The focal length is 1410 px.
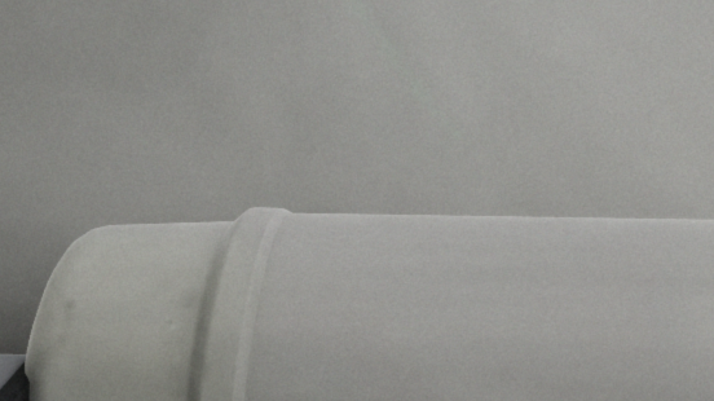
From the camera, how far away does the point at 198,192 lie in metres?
0.25

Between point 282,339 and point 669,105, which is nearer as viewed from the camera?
point 282,339

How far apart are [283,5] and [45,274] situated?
0.205 feet

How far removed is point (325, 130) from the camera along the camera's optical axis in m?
0.25

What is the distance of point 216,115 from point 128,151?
0.02 metres

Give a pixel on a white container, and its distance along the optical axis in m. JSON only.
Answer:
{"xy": [166, 351], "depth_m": 0.128}

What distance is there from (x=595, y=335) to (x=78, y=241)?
0.05 metres

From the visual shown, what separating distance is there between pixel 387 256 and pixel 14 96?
5.09 inches

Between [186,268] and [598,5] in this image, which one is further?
[598,5]

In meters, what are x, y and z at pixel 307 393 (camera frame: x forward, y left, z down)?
(0.124, 0.004, 0.017)

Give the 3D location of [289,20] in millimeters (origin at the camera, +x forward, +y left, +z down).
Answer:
(243, 12, -31)

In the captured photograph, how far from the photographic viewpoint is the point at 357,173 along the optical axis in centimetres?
25.0

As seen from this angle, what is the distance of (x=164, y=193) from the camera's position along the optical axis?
24.8cm

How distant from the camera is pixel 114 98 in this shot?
0.24 meters

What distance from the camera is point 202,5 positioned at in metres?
0.24

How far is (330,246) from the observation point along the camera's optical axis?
0.436 ft

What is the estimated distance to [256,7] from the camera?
24.3 centimetres

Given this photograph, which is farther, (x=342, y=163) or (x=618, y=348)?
(x=342, y=163)
